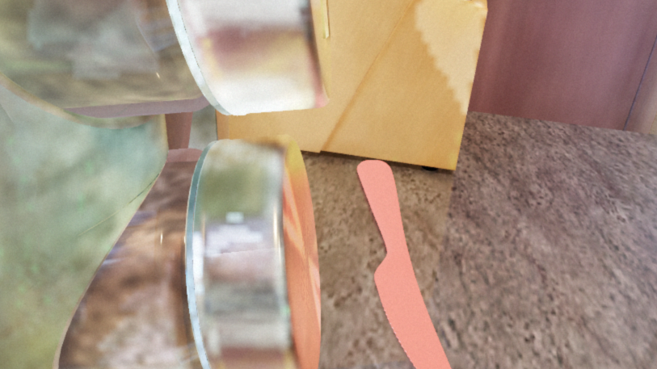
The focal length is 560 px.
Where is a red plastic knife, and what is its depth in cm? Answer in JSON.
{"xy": [403, 291], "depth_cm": 27.2}
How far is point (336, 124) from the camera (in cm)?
36.5
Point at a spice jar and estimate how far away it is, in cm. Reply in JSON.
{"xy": [246, 283], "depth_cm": 7.8}
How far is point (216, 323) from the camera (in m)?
0.078
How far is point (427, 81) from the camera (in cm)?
34.1
